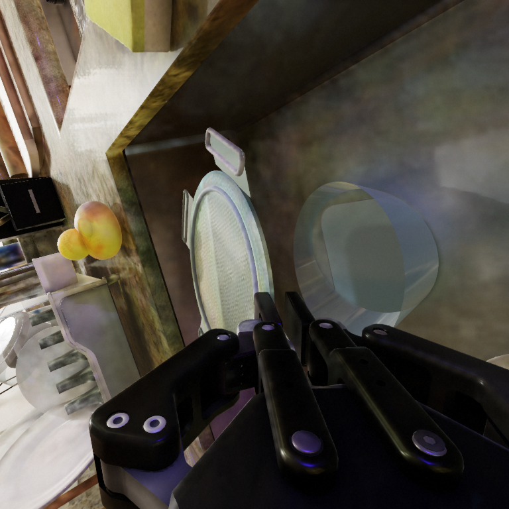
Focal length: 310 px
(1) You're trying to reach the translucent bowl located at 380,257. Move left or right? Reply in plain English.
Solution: Going by the photo, right.
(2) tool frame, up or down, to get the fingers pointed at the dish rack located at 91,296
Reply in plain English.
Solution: The gripper should go down.
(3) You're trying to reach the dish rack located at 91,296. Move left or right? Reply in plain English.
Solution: Going by the photo, left.
